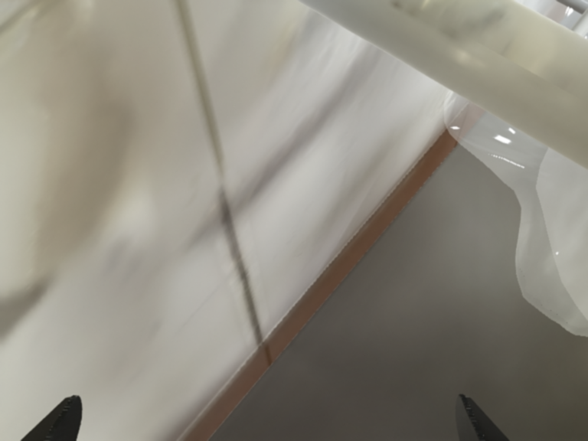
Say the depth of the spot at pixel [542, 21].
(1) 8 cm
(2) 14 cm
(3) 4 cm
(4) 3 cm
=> (2) 14 cm
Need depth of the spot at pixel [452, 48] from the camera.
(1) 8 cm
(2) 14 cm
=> (2) 14 cm
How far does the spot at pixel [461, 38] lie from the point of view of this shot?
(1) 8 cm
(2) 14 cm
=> (2) 14 cm
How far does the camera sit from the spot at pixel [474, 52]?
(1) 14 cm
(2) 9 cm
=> (1) 14 cm
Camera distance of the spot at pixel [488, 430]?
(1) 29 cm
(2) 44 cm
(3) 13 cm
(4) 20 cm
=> (3) 13 cm
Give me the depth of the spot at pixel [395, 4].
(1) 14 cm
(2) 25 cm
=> (1) 14 cm
